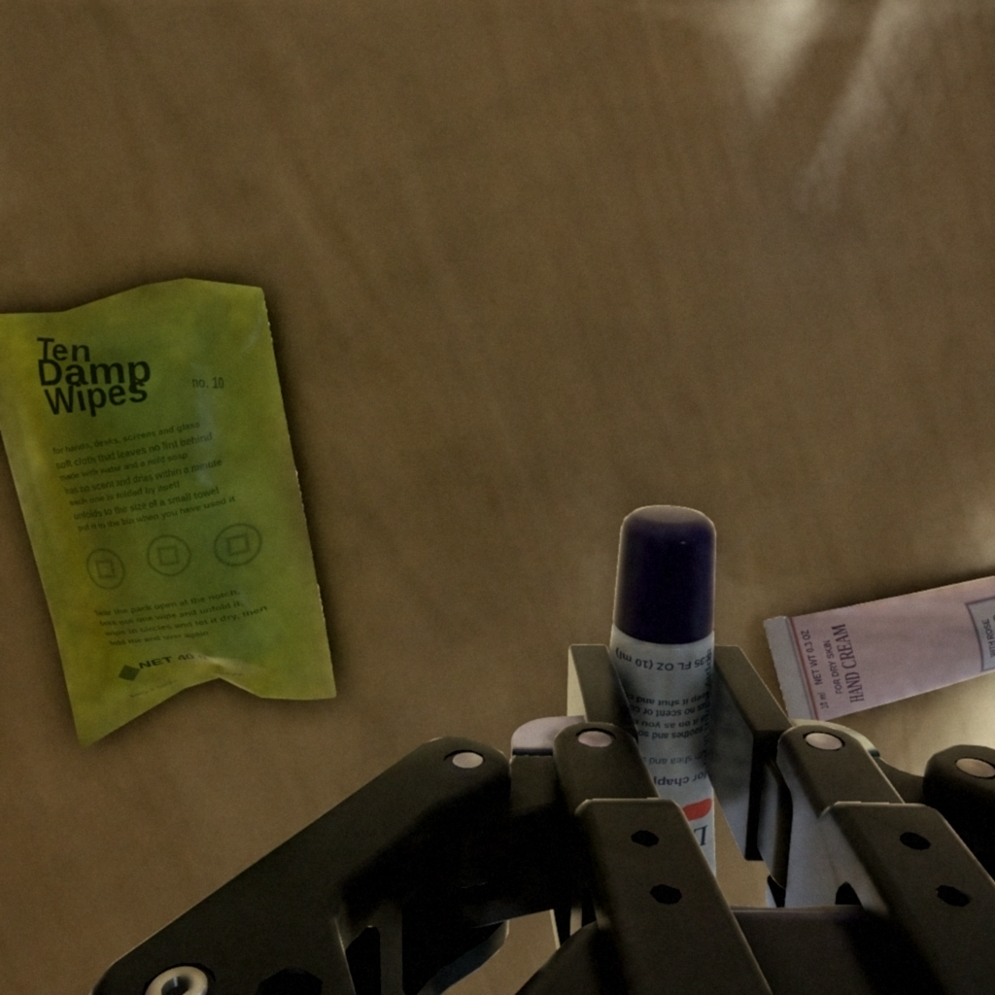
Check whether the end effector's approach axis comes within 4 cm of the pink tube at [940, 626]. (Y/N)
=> N
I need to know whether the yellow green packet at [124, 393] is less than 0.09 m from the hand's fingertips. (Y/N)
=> N
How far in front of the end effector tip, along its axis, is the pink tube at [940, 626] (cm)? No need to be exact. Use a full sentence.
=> The forward distance from the fingertips along the tool axis to the pink tube at [940, 626] is 3 cm.
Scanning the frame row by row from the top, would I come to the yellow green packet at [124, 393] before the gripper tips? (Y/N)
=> Y.
